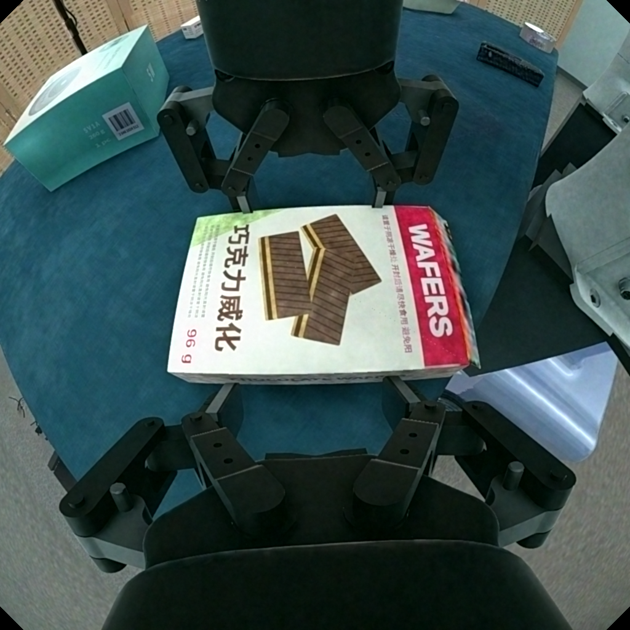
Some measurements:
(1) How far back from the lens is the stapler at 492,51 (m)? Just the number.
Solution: 0.272
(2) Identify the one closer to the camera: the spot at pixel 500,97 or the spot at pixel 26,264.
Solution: spot at pixel 26,264
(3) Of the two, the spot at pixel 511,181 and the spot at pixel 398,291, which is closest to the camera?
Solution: spot at pixel 398,291
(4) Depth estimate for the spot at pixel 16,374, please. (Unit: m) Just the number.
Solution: 0.172
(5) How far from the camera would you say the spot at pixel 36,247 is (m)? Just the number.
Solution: 0.211
